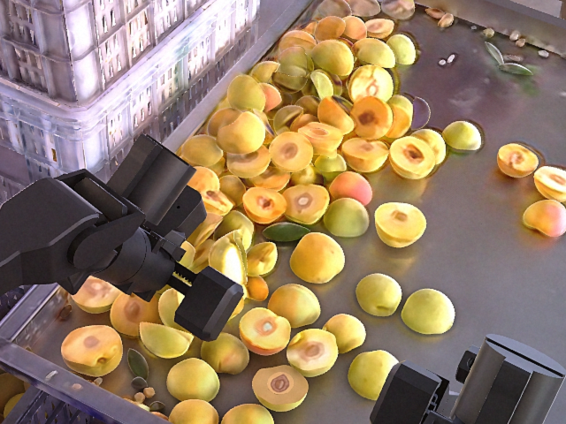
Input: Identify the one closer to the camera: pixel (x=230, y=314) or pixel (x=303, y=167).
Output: Looking at pixel (x=230, y=314) and pixel (x=303, y=167), the camera sits closer to pixel (x=230, y=314).
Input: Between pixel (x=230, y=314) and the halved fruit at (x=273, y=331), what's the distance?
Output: The halved fruit at (x=273, y=331) lies at a distance from pixel (x=230, y=314) of about 0.28m.
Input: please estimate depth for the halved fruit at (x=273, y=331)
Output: The halved fruit at (x=273, y=331) appears at a camera distance of 1.18m.
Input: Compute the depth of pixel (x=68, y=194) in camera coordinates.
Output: The scene depth at pixel (x=68, y=194) is 0.77m.
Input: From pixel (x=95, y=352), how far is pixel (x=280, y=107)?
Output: Measured point to point, pixel (x=95, y=352) and pixel (x=280, y=107) are 0.52m apart.
